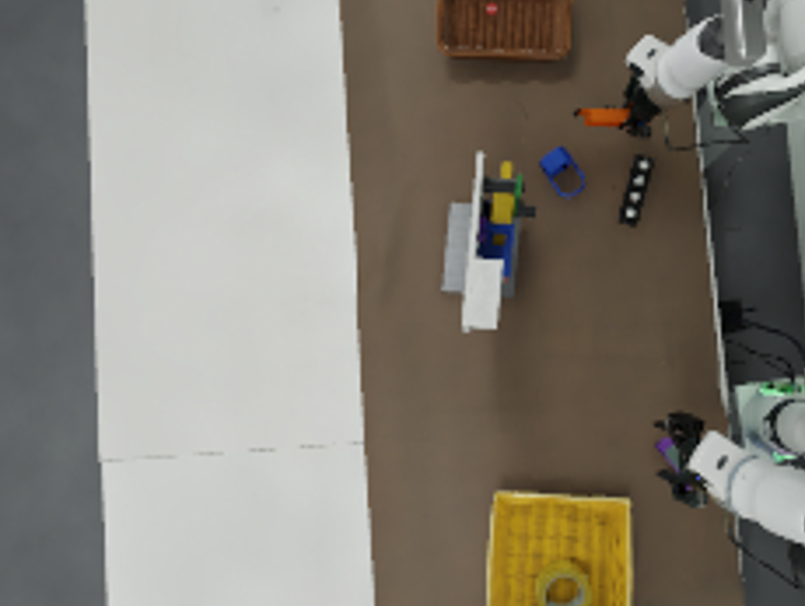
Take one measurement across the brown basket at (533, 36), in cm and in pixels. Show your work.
Real size ≈ 29.7 cm
Edge pixels: (437, 17), (569, 17)
Apparent size = 569 − 437 = 132 px
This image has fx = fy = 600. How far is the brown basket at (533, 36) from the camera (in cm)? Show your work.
Distance from the camera = focal length × real size ÷ apparent size = 600 × 29.7 ÷ 132 = 135.0 cm
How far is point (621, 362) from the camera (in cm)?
132.3
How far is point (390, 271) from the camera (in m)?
1.337
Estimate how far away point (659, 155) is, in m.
1.351
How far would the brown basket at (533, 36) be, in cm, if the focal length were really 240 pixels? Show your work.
Distance from the camera = focal length × real size ÷ apparent size = 240 × 29.7 ÷ 132 = 54.0 cm
